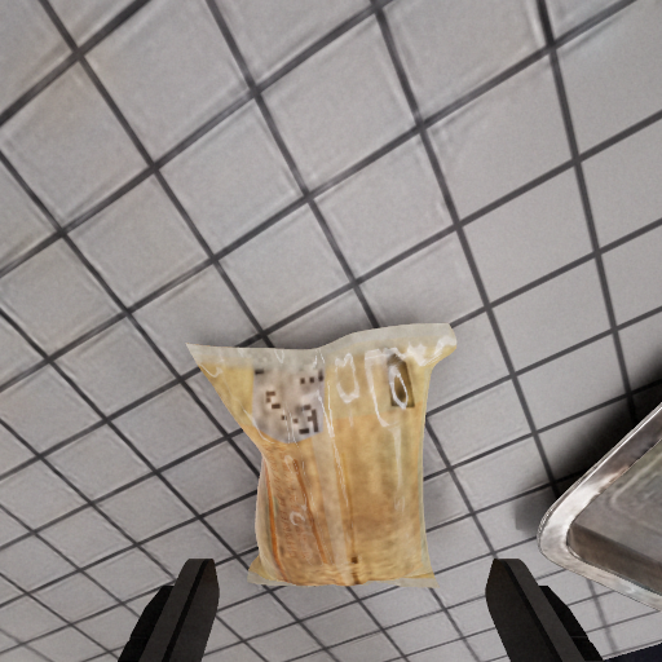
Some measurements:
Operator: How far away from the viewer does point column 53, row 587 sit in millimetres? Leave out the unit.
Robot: 175
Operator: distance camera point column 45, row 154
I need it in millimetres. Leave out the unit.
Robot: 99
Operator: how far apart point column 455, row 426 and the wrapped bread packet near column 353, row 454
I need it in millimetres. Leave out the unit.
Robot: 66
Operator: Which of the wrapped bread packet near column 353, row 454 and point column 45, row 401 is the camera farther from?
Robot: point column 45, row 401
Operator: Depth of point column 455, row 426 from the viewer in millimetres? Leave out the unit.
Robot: 138
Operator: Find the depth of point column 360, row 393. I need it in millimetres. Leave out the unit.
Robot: 100
